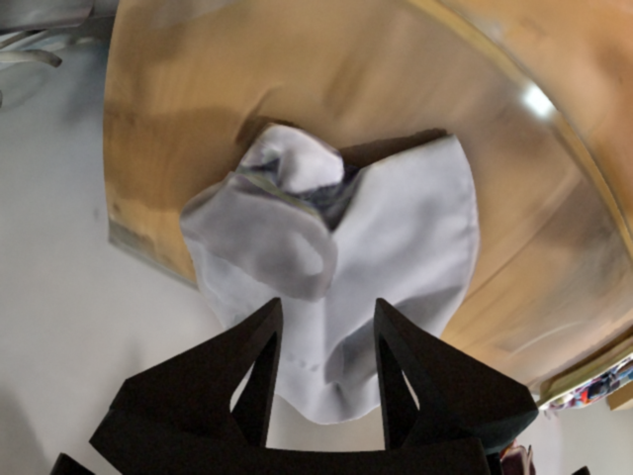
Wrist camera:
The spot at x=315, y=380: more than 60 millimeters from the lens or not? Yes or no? yes
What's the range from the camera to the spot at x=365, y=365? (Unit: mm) The distance between the lens and the spot at x=365, y=365 is 159 millimeters.
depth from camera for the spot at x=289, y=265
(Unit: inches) The depth of the spot at x=289, y=265 is 5 inches.
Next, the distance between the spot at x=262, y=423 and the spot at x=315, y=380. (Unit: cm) The 3D distance between the spot at x=262, y=423 and the spot at x=315, y=380 comes to 9 centimeters.
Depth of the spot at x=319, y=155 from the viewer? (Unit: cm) The distance between the lens and the spot at x=319, y=155 is 13 centimeters.
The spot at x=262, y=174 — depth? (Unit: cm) Along the camera's viewing axis, the spot at x=262, y=174 is 15 centimeters out.
